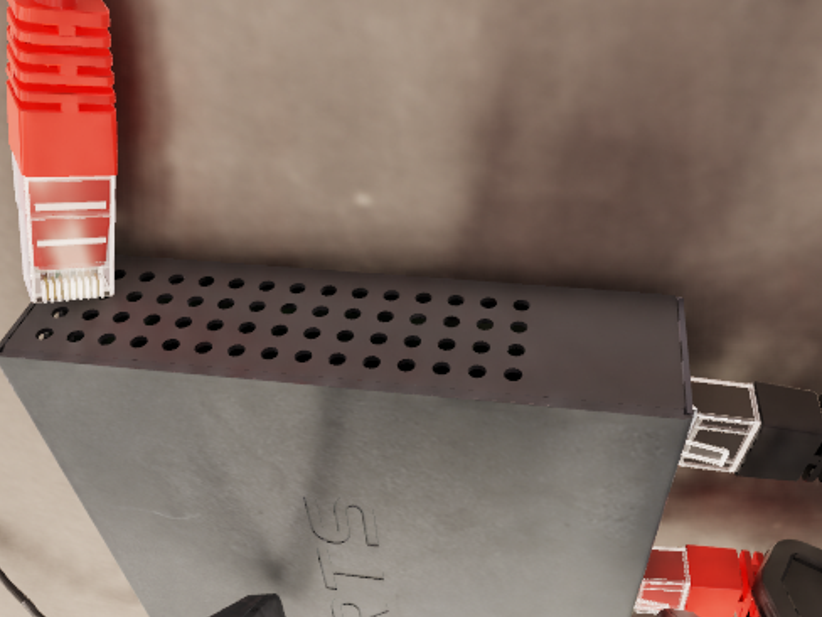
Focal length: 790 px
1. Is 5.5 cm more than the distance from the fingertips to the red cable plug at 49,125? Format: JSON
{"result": false}
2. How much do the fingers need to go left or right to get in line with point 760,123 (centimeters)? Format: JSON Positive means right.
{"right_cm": 3.5}
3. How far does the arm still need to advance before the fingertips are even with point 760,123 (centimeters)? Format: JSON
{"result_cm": 1.9}
